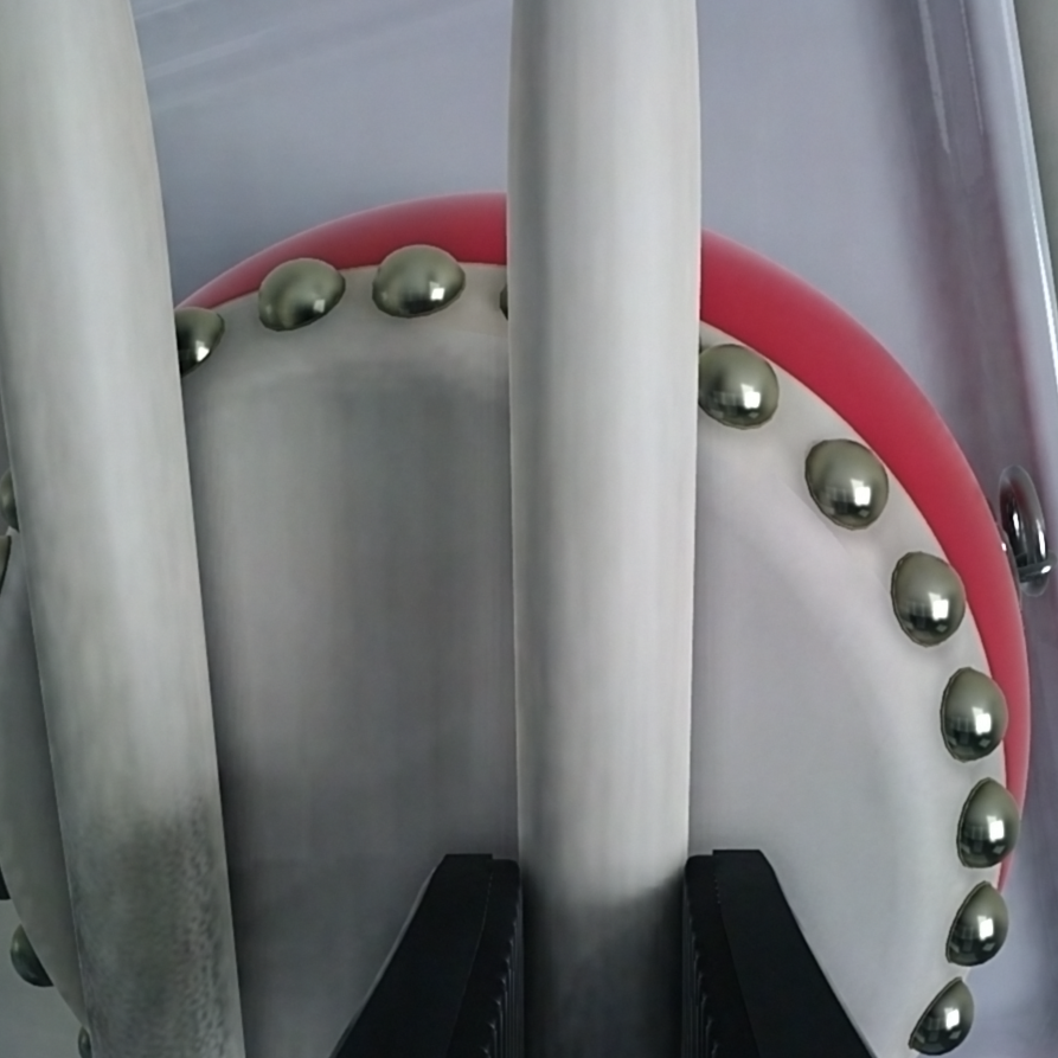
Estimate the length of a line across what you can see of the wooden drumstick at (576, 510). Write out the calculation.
True size ≈ 1.4 cm
Edges: (512, 510), (694, 510)
Size in the image = 694 - 512 = 182 px
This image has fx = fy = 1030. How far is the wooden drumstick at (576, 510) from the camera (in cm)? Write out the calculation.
Distance from the camera = focal length · true size / size in the image = 1030 · 1.4 / 182 = 7.9 cm
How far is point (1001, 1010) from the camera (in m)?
0.220
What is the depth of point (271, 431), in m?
0.100
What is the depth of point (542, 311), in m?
0.071
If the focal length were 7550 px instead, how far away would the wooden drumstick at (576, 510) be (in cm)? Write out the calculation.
Distance from the camera = focal length · true size / size in the image = 7550 · 1.4 / 182 = 58.1 cm
